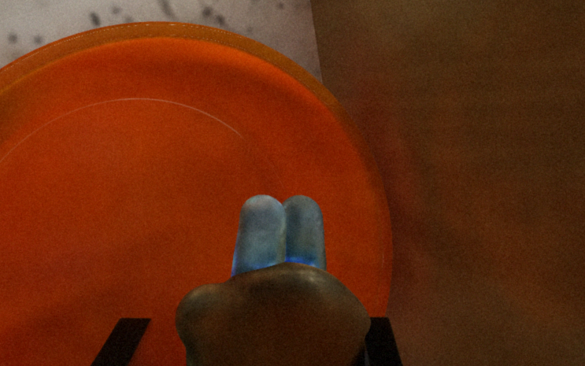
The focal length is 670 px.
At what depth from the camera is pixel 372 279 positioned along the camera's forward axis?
9.44 inches

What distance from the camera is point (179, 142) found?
0.773ft

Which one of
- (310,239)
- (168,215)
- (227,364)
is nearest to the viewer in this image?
(227,364)

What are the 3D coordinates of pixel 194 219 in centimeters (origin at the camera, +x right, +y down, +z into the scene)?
(-3.5, 1.3, 24.3)

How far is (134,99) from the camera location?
225 mm

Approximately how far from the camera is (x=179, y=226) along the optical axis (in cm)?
24.1

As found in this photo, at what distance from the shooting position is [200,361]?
0.132 m

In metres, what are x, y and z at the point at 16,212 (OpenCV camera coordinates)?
(-0.088, 0.010, 0.214)

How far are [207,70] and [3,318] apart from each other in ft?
0.341

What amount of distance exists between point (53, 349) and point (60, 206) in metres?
0.049

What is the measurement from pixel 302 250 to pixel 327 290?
0.016 meters

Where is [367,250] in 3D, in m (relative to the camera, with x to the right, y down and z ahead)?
(0.027, 0.024, 0.241)

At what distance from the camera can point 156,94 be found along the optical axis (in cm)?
22.7

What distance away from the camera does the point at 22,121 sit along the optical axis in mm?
206

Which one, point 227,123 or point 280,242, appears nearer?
point 280,242

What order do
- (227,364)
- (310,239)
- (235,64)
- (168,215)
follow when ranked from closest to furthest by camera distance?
(227,364), (310,239), (235,64), (168,215)

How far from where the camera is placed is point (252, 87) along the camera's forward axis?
8.87 inches

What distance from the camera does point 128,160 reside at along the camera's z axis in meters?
0.228

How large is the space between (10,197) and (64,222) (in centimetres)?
1.9

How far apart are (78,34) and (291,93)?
72 millimetres

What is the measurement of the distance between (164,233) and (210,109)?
1.85 inches

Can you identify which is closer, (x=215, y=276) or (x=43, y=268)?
(x=43, y=268)

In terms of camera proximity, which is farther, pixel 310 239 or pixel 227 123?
pixel 227 123
